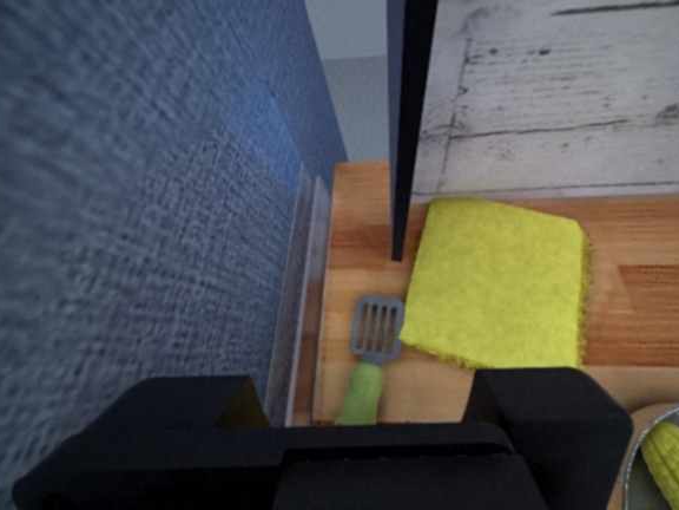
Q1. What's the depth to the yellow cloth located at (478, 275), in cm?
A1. 16.7

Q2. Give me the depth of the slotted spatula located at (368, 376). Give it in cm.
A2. 15.3

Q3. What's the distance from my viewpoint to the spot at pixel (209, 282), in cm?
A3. 13.1

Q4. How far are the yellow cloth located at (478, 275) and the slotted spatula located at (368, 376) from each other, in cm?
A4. 9.1

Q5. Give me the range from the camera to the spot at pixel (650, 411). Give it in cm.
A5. 11.8

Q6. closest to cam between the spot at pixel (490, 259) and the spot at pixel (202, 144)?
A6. spot at pixel (202, 144)

